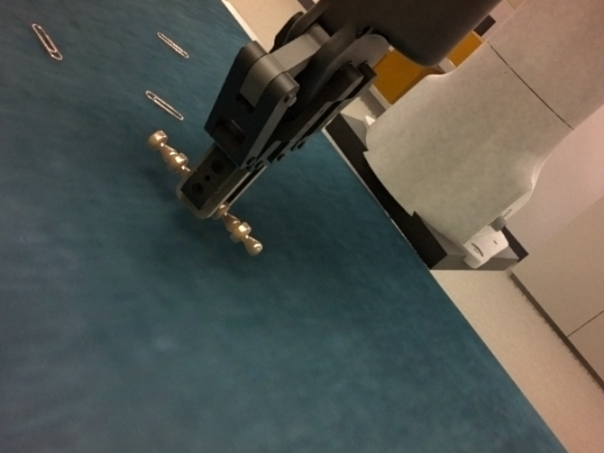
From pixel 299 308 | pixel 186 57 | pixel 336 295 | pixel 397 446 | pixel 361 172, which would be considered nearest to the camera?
pixel 397 446

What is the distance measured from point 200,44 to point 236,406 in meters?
0.360

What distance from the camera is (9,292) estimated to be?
0.248 meters

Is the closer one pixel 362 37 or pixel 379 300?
pixel 362 37

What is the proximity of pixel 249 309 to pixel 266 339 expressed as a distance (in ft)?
0.060

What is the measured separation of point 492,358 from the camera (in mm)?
541

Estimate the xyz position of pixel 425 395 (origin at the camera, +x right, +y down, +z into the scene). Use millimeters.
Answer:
(75, 103, 419)

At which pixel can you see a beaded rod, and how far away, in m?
[241, 231], 0.344 m

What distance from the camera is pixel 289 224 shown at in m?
0.451

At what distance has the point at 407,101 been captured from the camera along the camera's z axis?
0.642 metres

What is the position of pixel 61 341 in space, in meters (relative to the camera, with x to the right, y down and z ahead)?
(-0.087, 0.042, 0.249)

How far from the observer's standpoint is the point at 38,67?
0.366 metres

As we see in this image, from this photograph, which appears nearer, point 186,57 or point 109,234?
point 109,234

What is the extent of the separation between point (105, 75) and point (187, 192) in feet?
0.410

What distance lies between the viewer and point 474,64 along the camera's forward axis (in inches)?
23.19

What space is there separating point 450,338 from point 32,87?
0.330 m

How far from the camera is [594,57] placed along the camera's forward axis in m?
0.540

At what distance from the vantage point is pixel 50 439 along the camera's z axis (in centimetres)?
21.8
